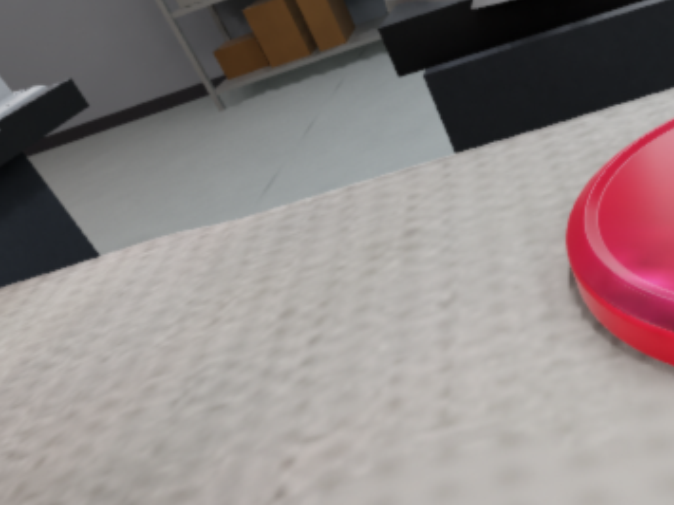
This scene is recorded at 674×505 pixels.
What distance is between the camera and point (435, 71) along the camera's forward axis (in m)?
0.341

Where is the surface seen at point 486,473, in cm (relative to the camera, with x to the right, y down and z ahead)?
(2.7, 3.7, 12.0)

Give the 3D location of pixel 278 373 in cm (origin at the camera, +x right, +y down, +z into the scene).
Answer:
(-1.0, 2.8, 17.8)

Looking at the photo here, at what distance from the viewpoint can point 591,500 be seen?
0.105 meters

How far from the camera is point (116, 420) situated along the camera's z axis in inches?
7.63

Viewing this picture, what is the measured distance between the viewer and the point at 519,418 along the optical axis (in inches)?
4.98

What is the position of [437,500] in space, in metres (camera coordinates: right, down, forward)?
(0.019, 0.041, 0.121)

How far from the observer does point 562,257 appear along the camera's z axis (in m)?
0.161

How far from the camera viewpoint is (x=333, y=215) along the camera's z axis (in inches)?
9.52

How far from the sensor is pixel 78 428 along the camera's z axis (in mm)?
199

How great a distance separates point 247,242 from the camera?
0.834ft

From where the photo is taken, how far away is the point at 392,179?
0.246 meters
